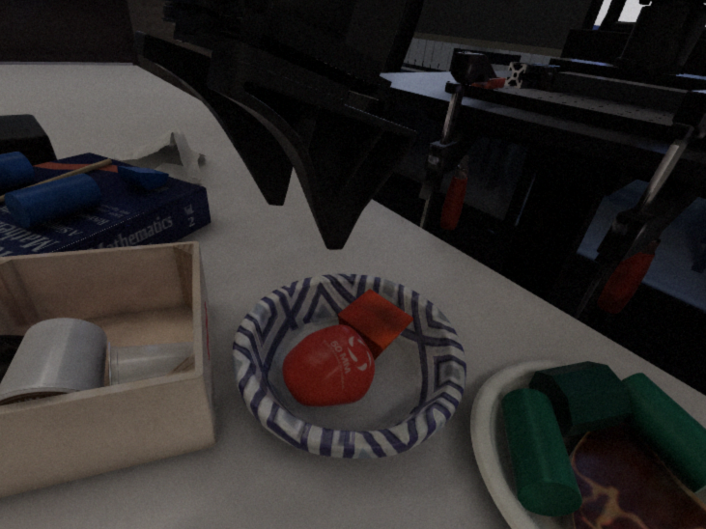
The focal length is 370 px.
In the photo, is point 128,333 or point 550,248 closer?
point 128,333

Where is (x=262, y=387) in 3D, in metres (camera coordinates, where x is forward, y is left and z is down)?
(0.212, 0.052, 0.070)

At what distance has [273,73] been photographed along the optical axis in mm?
128

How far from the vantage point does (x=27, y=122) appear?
45.7 cm

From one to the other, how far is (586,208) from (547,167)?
62 millimetres

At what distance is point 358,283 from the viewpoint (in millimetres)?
299

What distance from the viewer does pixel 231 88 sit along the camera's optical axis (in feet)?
0.40

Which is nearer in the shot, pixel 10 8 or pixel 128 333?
pixel 128 333

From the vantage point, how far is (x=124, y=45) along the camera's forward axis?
4.171 feet

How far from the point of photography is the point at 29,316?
10.24 inches

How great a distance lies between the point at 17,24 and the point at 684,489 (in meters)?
1.68

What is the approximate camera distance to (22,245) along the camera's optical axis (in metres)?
0.28

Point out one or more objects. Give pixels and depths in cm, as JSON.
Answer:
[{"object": "crumpled white paper", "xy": [189, 165], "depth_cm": 50.0}, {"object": "plastic cup", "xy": [72, 343], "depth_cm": 18.4}, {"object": "green cylinder", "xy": [657, 409], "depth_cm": 22.2}, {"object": "red foam toy", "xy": [317, 357], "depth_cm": 22.0}, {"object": "blue cylinder", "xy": [52, 207], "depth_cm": 30.2}]

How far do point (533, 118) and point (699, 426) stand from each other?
0.28 meters

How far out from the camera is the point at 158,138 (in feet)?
1.74

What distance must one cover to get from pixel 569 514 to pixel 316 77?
0.24 meters

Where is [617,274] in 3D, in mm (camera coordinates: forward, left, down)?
(386, -269, 11)

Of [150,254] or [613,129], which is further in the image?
[613,129]
